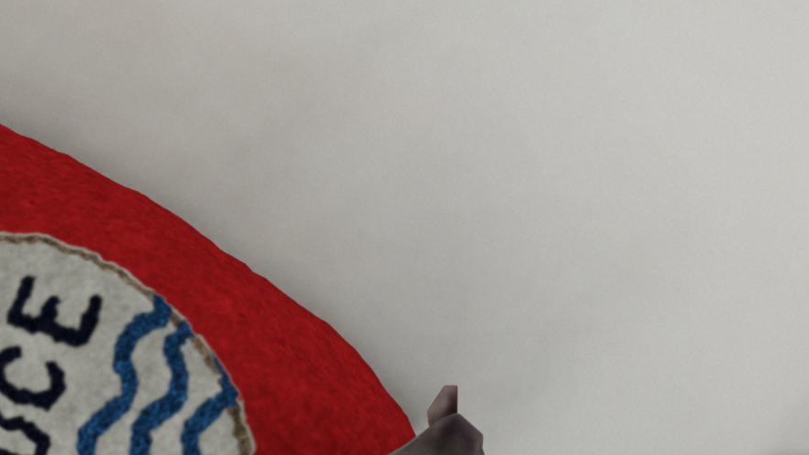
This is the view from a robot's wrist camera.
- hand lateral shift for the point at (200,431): left: 0.08 m
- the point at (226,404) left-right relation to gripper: left
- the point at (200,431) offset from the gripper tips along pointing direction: 0.03 m
